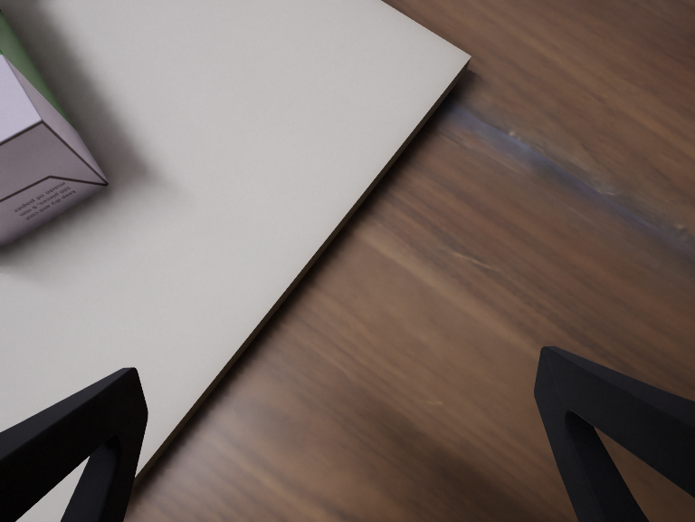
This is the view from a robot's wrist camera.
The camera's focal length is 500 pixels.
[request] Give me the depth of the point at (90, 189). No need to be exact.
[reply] Approximately 0.24 m
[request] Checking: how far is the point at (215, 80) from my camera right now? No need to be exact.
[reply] Approximately 0.26 m
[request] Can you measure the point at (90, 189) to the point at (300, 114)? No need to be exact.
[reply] Approximately 0.11 m
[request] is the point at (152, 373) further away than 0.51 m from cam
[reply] Nope
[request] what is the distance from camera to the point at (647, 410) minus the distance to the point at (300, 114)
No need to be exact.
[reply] Approximately -0.18 m
